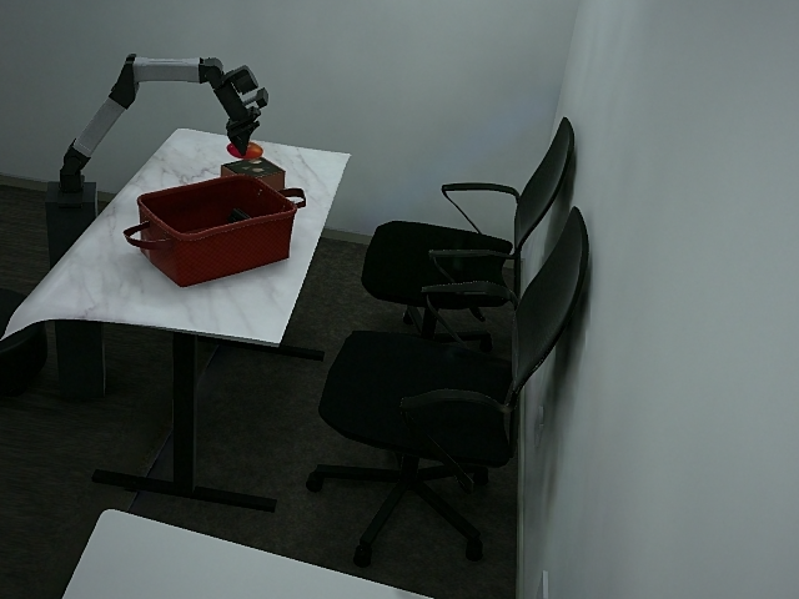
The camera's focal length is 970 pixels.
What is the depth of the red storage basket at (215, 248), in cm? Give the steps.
Physical span ≈ 43.4 cm
Edges: (136, 246), (296, 211)
Apparent span = √((296 - 136)² + (246 - 211)²) = 164 px
Distance from the camera = focal length · physical span / apparent span = 970 · 43.4 / 164 = 256.7 cm
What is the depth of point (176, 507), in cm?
286.9
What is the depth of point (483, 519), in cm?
297.7
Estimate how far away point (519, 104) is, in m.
3.994
